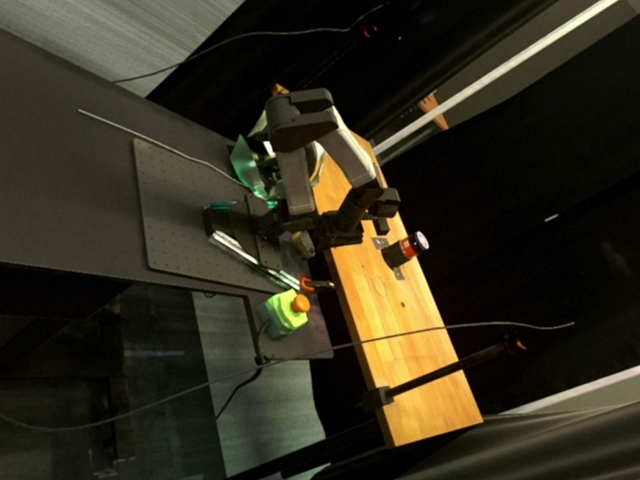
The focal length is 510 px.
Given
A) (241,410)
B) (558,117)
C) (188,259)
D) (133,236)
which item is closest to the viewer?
(133,236)

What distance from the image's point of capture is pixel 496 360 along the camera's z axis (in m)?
1.958

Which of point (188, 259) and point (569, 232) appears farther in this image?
point (569, 232)

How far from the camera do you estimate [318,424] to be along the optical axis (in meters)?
2.377

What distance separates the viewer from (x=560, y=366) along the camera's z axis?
1.787 meters

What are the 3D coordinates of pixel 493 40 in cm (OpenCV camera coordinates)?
(68.4, -78.7, 197.7)

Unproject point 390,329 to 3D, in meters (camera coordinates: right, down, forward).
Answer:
(0.208, 0.265, 1.496)

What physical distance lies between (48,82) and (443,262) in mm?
1595

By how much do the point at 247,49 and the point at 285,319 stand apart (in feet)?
3.099

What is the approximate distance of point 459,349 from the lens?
2.040 metres

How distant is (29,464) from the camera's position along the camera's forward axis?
1.408m

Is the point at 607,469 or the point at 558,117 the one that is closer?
the point at 607,469

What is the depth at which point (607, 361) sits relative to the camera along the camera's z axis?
1.693 m

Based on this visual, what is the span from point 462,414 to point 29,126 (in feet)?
4.570

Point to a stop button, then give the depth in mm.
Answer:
[287,309], 1083 mm

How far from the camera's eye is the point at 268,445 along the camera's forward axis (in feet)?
6.844

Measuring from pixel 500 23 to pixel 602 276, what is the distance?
100.1 cm

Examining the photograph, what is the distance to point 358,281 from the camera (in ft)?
4.887
